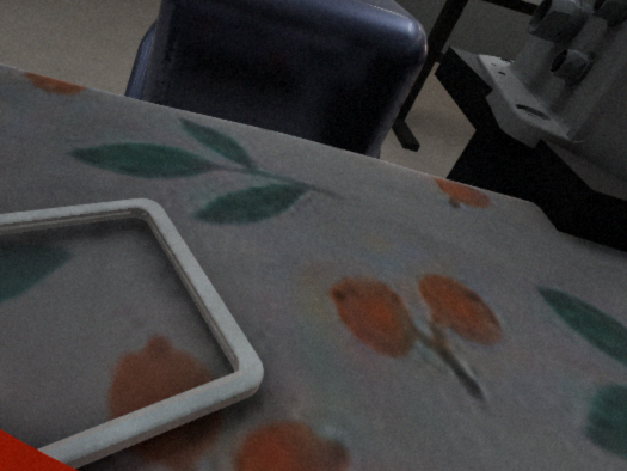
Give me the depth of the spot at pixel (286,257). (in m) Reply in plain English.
It's 0.131 m away.
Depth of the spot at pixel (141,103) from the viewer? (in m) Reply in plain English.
0.169 m, roughly.
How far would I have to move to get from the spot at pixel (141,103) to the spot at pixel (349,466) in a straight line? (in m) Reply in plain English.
Looks like 0.139 m.
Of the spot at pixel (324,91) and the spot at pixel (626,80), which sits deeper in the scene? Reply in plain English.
That's the spot at pixel (324,91).
